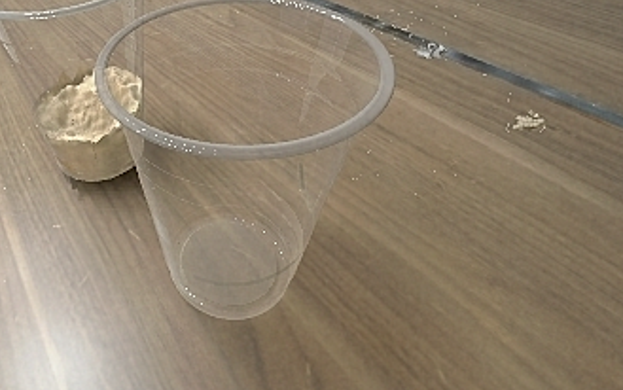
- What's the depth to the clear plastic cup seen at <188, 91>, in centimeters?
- 18.0 cm.
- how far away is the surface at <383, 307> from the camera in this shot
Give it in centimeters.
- I'd say 23.1 cm.
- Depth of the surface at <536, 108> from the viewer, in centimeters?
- 35.5 cm, roughly.
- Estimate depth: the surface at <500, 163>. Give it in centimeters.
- Estimated at 31.1 cm.
